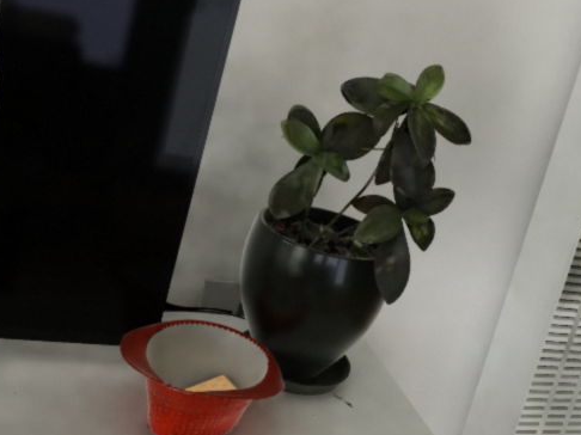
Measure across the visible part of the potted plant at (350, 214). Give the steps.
True size ≈ 48.1 cm
Edge pixels: (301, 378), (393, 74)
Apparent size = √((393 − 301)² + (378 − 74)²) = 318 px
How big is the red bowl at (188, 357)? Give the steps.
True size ≈ 16.7 cm
Edge pixels: (184, 319), (226, 433)
Apparent size = √((226 − 184)² + (433 − 319)²) = 121 px
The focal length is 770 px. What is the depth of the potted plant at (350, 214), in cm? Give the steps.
Depth = focal length × true size ÷ apparent size = 770 × 48.1 ÷ 318 = 116.5 cm
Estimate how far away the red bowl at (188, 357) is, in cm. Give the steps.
Depth = focal length × true size ÷ apparent size = 770 × 16.7 ÷ 121 = 106.3 cm
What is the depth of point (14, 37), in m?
0.953
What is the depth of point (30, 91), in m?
0.972
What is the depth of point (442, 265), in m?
1.587
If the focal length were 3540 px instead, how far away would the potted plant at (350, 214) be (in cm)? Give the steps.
Depth = focal length × true size ÷ apparent size = 3540 × 48.1 ÷ 318 = 535.5 cm
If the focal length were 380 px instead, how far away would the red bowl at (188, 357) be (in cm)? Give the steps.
Depth = focal length × true size ÷ apparent size = 380 × 16.7 ÷ 121 = 52.4 cm
